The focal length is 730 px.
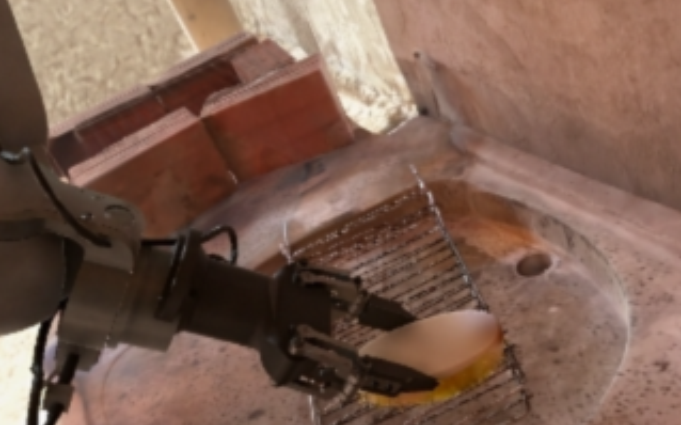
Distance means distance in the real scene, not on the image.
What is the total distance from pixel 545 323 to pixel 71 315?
1.287 feet

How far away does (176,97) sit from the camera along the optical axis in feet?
4.232

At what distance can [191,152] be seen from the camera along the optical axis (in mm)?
1057

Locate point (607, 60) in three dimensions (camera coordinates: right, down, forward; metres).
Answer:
(0.228, -0.129, 0.591)

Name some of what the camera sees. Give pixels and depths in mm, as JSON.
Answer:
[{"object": "yellow scrubbing brush", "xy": [455, 359], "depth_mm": 513}, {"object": "brick", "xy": [306, 112], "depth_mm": 1064}]

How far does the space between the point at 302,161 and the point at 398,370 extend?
64.2 cm

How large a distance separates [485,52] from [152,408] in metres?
0.489

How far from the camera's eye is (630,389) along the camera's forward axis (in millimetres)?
490

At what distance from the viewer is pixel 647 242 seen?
2.003 ft

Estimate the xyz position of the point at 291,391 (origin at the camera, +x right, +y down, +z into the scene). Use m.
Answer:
(-0.040, 0.163, 0.683)

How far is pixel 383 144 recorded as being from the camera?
3.393ft

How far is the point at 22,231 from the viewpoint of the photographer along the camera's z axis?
42.7cm

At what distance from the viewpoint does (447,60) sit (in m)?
0.873

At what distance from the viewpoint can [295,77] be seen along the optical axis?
41.06 inches
